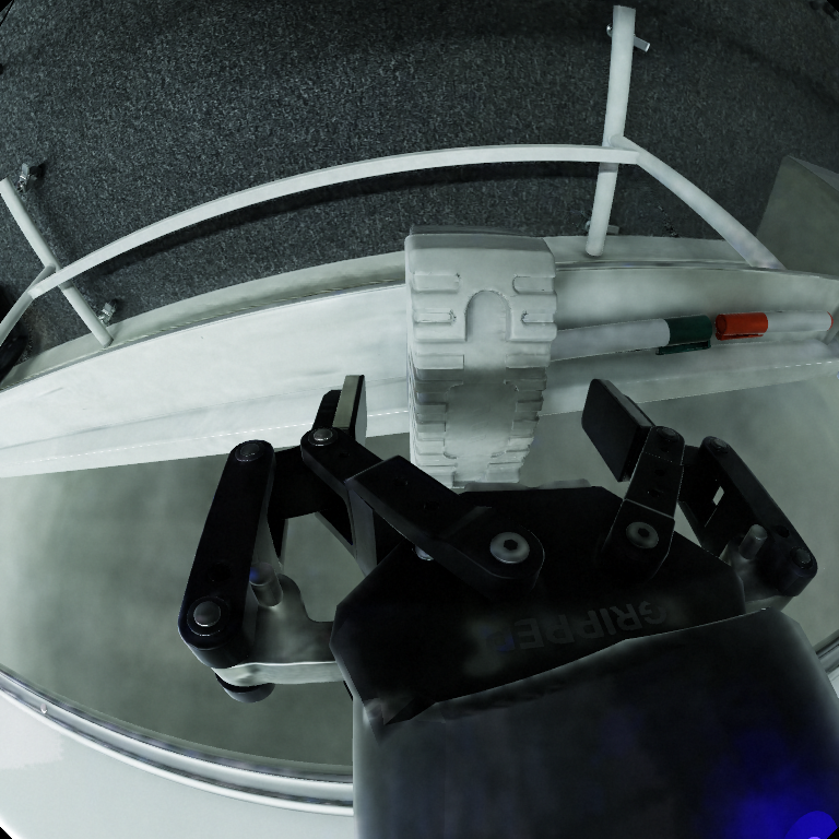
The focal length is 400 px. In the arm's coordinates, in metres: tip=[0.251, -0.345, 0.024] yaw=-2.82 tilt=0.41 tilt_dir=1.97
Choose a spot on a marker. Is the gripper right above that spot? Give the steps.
Marker: pixel (621, 335)
Going straight down, the gripper lands at: (465, 336)
Gap right in the picture ≈ 0.100 m
Gap up in the picture ≈ -0.017 m
Picture right, in the arm's axes = (cos(yaw), sin(yaw)) = (cos(-2.82), sin(-2.82)) = (-0.949, -0.316)
Picture up, in the arm's axes = (-sin(yaw), cos(yaw)) = (0.316, -0.949)
Move = gap right * picture right + gap up * picture up = 0.100 * (-0.949, -0.316) + (-0.017) * (0.316, -0.949) = (-0.100, -0.015) m
Target = tip + move = (0.251, -0.345) + (-0.100, -0.015) = (0.151, -0.360) m
Length of the move = sqrt((-0.100)^2 + (-0.015)^2) = 0.101 m
Lined up (within 0.02 m)? 0.101 >= 0.02, so no
